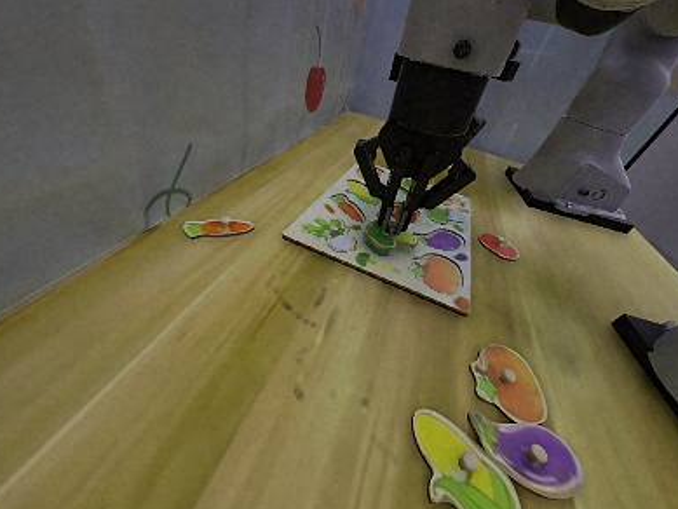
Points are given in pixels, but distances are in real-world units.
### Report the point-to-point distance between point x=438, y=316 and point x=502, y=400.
8.7 cm.

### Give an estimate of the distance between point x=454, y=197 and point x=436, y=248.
17.3 cm.

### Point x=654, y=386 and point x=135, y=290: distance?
50.1 cm.

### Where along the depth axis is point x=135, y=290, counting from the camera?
24.2 cm.

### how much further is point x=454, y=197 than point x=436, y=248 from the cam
12.5 cm.

